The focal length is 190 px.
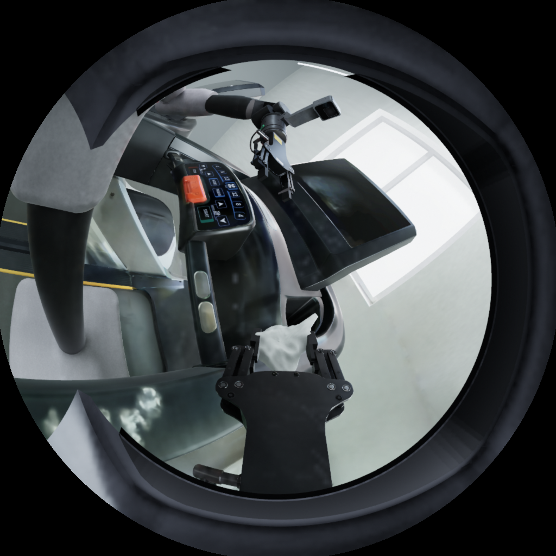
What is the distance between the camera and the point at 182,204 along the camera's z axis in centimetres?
37.6

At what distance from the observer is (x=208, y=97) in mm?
320

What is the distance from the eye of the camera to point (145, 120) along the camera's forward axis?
410mm

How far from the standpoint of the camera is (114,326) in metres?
0.570

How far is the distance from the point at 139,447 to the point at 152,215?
1.734m

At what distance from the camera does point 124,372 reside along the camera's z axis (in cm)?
50.1

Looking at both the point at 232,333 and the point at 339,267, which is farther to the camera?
the point at 339,267

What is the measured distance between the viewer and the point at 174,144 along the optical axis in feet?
1.779

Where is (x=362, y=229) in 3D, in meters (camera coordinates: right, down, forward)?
(0.262, -0.149, 0.553)

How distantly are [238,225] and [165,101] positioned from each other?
445mm

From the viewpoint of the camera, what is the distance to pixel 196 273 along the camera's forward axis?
0.302 metres

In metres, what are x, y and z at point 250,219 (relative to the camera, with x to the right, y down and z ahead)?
(-0.057, -0.122, 0.387)

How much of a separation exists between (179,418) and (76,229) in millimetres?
286

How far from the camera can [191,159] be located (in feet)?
2.069

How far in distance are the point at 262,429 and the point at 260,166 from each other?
1.033 ft

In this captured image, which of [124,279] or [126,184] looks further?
[126,184]

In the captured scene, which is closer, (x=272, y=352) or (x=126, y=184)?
(x=272, y=352)
